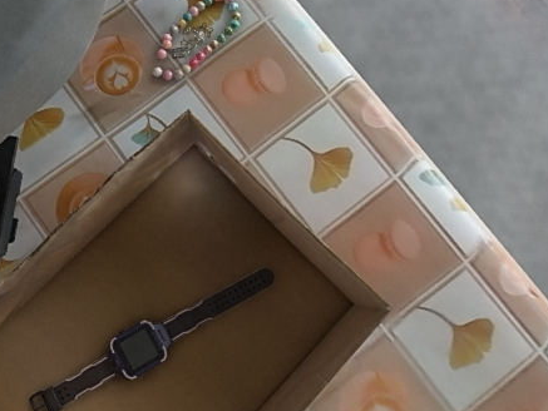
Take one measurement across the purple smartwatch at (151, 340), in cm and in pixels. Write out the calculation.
True span ≈ 4.1 cm
Edges: (140, 321), (164, 360)
Span in pixels = √((164 − 140)² + (360 − 321)²) = 46 px
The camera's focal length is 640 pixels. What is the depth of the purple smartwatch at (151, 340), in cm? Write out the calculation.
Distance from the camera = focal length × true span ÷ span in pixels = 640 × 4.1 ÷ 46 = 57.0 cm
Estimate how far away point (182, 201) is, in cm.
61.9
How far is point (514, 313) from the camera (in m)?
0.605
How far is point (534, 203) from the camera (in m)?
1.136
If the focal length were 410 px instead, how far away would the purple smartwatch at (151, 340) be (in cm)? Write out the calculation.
Distance from the camera = focal length × true span ÷ span in pixels = 410 × 4.1 ÷ 46 = 36.5 cm
